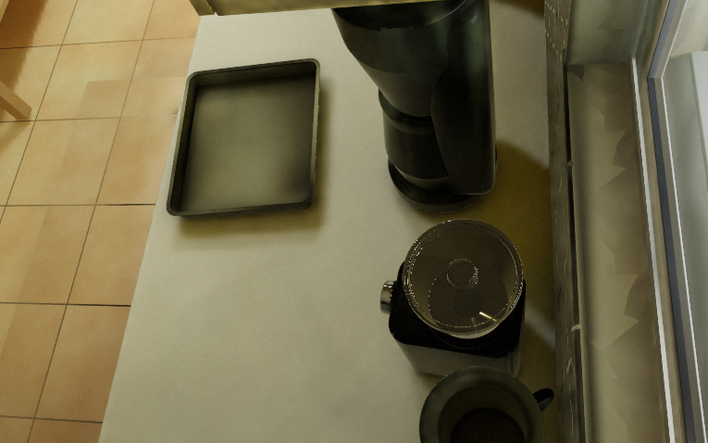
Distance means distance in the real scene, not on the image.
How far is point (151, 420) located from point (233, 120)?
1.666 feet

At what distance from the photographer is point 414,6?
64.0 cm

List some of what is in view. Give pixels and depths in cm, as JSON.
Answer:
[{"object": "dark baking tray", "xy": [270, 168], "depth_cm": 110.1}, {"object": "coffee grinder", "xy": [436, 318], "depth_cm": 66.5}, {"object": "metal container", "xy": [477, 411], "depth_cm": 86.2}]

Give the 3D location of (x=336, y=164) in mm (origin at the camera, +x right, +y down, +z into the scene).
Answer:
(-28, -93, 1078)

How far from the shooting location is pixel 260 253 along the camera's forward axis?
1041 millimetres

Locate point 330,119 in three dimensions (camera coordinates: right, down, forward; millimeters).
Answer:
(-38, -173, 1118)

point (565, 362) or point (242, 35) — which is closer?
point (565, 362)

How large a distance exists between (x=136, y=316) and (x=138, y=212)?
1.307 metres

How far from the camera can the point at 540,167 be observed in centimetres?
99.5

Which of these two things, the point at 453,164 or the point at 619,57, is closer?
the point at 619,57

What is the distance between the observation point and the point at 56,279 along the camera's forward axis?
223.7 cm

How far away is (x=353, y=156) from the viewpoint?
1.078m

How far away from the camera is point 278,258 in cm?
103.0

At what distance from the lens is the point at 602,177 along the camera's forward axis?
0.611m

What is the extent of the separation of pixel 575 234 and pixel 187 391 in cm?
62.8

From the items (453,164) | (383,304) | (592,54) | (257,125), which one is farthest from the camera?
(257,125)

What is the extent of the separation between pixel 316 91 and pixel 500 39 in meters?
0.323

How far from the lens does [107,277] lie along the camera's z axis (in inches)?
86.45
